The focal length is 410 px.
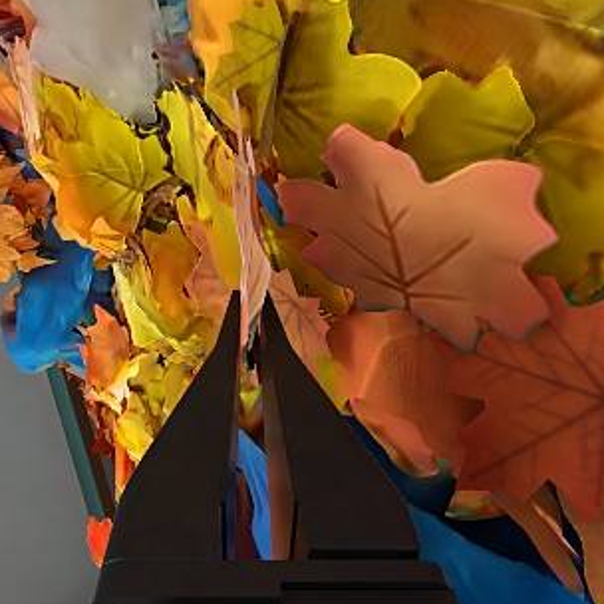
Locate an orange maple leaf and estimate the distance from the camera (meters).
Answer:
(603, 364), 0.132 meters

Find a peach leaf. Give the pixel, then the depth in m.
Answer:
(485, 239), 0.130 m

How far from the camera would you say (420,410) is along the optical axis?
207 millimetres

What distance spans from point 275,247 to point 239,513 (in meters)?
0.15

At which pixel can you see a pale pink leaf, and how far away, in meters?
(259, 269), 0.120 meters

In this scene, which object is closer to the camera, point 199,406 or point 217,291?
point 199,406

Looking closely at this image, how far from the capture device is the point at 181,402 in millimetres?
105

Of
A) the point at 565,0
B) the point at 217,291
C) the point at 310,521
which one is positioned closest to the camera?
the point at 310,521

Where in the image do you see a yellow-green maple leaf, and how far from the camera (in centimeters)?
[263,66], 13.3 centimeters

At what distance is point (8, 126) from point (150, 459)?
1.072 ft

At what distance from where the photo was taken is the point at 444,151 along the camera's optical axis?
156 millimetres

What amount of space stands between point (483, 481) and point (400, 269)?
0.215 ft

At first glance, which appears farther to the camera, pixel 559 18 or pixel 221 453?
pixel 559 18

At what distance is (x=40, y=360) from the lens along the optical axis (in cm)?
52.4

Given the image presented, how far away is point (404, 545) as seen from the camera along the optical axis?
0.294ft

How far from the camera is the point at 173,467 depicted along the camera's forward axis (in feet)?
0.30

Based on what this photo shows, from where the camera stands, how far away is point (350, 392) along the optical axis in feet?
0.75

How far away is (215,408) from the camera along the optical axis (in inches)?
4.14

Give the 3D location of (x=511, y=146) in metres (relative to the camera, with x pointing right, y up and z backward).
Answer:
(0.070, 0.058, -0.147)

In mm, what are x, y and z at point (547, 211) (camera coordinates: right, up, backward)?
(80, 35, -152)

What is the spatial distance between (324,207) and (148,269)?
157mm
